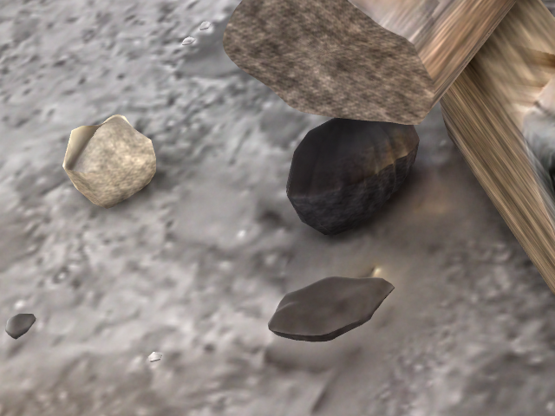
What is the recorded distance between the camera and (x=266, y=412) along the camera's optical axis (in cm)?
87.7

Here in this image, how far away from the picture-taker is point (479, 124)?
891 millimetres

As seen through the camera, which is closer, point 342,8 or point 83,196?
point 342,8

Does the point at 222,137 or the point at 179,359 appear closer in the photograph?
the point at 179,359

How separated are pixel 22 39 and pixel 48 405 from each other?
268 millimetres

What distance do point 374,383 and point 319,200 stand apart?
9.1cm

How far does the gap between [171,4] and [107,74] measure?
5.9 cm

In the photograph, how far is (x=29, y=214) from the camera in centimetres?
100.4

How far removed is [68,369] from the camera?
0.920m

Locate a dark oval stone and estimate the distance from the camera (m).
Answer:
(376,158), 0.937 m

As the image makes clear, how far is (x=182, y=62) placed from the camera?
1068 mm

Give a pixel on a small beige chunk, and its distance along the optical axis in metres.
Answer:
(101, 150), 0.977 metres

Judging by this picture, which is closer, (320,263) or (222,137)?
(320,263)

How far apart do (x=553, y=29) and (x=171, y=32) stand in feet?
0.885

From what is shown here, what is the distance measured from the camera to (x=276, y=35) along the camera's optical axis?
84.4cm

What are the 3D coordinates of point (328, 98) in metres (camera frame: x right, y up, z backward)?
(0.020, 0.043, -0.857)

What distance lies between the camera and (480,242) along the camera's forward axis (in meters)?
0.925

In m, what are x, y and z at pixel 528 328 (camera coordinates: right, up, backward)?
(0.102, -0.049, -0.881)

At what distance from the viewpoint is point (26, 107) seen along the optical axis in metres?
1.067
